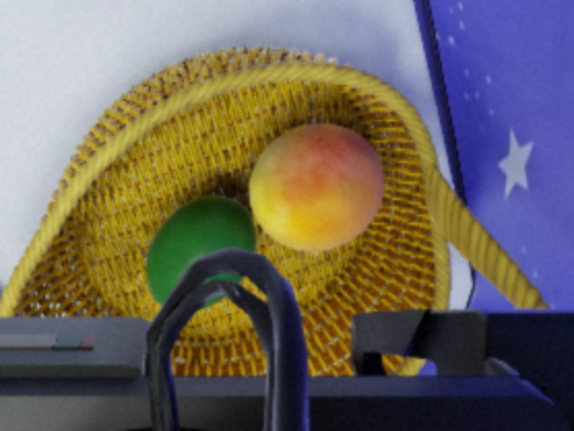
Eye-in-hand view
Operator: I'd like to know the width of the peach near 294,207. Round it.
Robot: 0.07 m
